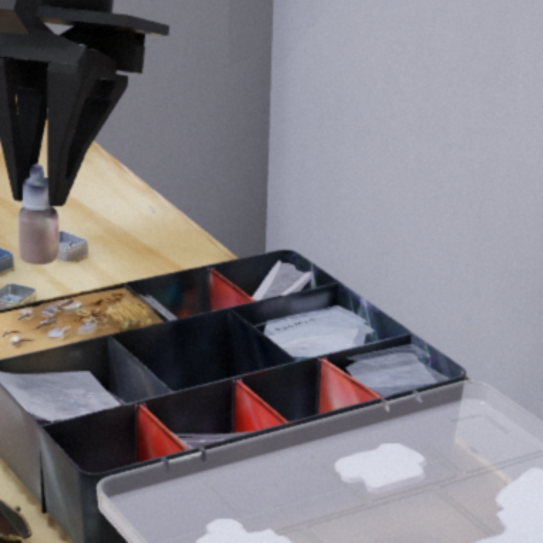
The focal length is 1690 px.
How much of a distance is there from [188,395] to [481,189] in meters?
1.74

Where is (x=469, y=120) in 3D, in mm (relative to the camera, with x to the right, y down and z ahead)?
(296, -226, 2528)

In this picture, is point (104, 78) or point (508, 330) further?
point (508, 330)

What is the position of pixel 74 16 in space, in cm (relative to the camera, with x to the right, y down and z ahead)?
(-9.9, -12.8, 85.7)

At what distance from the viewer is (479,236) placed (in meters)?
2.56

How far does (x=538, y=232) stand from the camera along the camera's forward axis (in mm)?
2420

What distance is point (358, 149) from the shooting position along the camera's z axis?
284.0 cm

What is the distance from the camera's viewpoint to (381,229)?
2.82m

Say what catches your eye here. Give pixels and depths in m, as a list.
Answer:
- organizer case (336, 512): 0.757 m
- brown sunglasses (6, 516): 0.793 m

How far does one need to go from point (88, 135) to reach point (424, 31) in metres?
1.75

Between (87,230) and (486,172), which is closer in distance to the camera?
(87,230)

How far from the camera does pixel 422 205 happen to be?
268.8 centimetres

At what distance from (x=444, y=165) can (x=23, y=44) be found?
5.870 feet

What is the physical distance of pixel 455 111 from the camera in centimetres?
255.9

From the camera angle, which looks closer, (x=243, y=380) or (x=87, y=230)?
(x=243, y=380)

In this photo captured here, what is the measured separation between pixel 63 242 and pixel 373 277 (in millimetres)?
1778

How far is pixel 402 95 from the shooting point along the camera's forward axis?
2686 mm

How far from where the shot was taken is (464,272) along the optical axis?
261.2cm
